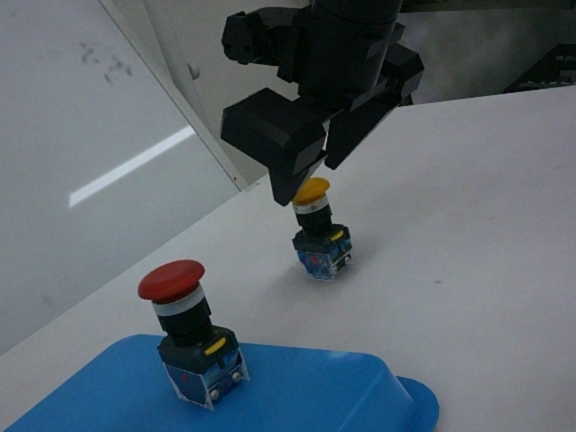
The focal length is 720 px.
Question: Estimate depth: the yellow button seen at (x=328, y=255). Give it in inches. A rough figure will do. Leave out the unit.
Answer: 23

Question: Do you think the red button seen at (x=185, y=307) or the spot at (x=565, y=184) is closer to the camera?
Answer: red button seen at (x=185, y=307)

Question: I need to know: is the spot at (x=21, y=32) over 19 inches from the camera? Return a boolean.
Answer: true

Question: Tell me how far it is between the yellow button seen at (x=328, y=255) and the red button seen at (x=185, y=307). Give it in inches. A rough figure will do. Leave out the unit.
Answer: 8

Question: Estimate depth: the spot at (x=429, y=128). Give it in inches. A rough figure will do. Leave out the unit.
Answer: 36

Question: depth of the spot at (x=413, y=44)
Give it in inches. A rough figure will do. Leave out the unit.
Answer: 80

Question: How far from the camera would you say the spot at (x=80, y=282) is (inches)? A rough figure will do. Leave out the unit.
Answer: 29

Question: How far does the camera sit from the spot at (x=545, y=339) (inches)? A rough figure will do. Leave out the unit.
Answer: 17

